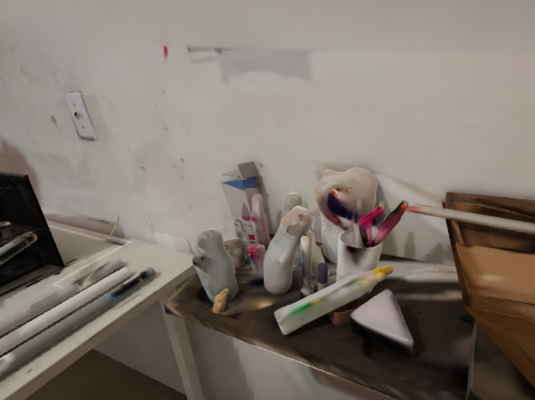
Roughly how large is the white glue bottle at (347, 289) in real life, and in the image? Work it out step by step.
Real size ~ 17.4 cm
Edges: (278, 324), (392, 267)
Size in the image = sqrt((392 - 278)**2 + (324 - 267)**2) = 127 px
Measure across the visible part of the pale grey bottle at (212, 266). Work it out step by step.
Real size ~ 5.3 cm
Edges: (197, 272), (231, 259)
Size in the image = sqrt((231 - 197)**2 + (272 - 259)**2) = 36 px
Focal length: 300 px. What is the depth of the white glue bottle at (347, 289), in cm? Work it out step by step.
Depth = focal length * real size / size in the image = 300 * 17.4 / 127 = 41.1 cm
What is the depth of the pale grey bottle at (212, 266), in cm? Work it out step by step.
Depth = focal length * real size / size in the image = 300 * 5.3 / 36 = 44.2 cm
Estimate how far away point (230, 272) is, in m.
0.459
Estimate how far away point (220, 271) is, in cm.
44.9
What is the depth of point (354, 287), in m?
0.394
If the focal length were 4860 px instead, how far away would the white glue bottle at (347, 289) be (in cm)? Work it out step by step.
Depth = focal length * real size / size in the image = 4860 * 17.4 / 127 = 665.9 cm
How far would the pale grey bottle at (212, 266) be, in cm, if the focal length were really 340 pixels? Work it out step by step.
Depth = focal length * real size / size in the image = 340 * 5.3 / 36 = 50.1 cm
